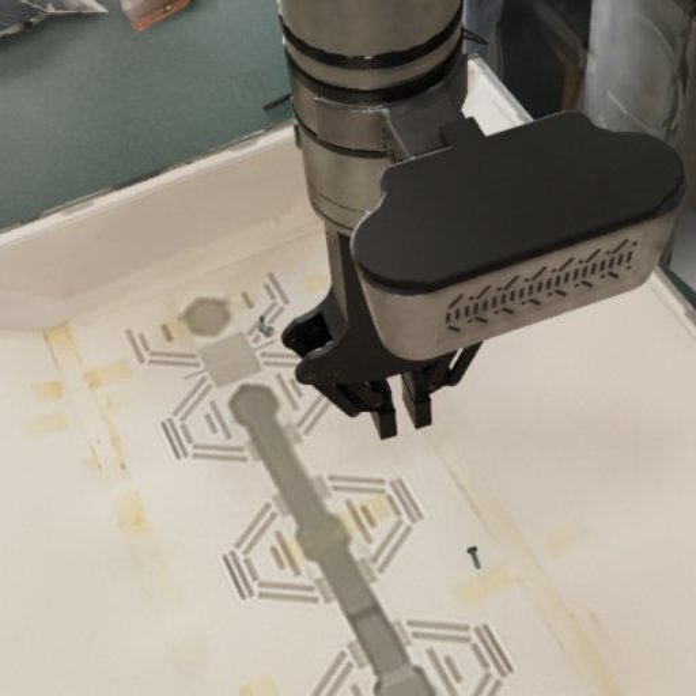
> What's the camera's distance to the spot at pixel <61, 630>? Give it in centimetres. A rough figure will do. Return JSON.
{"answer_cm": 56}
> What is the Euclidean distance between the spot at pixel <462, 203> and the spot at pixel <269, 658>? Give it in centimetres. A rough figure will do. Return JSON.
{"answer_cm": 27}
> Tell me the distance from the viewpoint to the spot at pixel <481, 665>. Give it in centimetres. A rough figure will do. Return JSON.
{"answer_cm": 55}
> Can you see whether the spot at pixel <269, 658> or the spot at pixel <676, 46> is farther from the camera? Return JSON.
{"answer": "spot at pixel <676, 46>"}
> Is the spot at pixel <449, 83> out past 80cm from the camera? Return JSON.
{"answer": false}
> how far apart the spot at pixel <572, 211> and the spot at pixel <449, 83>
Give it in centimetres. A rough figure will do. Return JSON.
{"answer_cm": 7}
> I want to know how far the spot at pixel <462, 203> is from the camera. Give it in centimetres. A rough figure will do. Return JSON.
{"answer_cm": 37}
